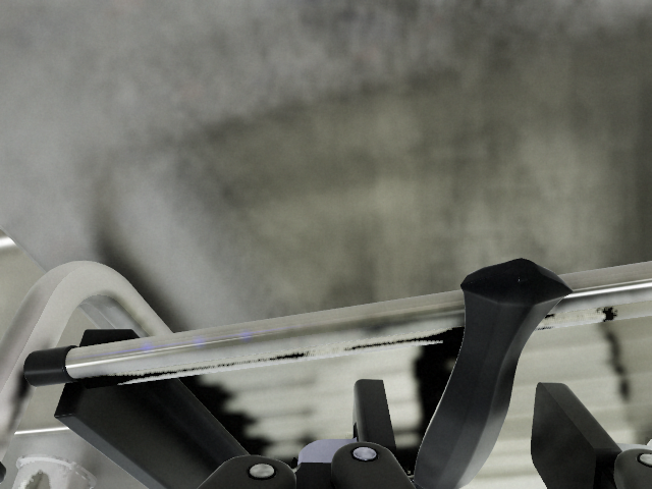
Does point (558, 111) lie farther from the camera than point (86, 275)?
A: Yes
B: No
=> B
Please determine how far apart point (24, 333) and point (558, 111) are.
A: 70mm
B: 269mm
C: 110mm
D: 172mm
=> D
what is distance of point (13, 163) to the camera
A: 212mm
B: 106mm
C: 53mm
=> A
